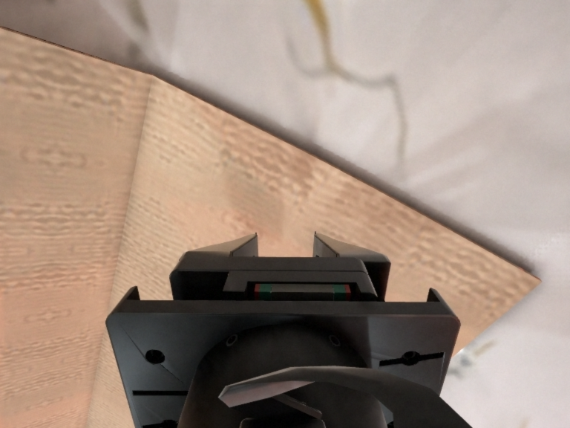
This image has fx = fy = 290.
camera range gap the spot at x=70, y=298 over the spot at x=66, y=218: 5.1 centimeters
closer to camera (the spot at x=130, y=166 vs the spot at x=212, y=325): the spot at x=212, y=325
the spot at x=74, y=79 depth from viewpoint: 18.1 centimeters
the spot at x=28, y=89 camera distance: 17.3 centimeters
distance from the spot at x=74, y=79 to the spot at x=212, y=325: 18.5 centimeters
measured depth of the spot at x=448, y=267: 19.7 centimeters
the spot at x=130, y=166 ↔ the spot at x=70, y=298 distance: 15.4 centimeters
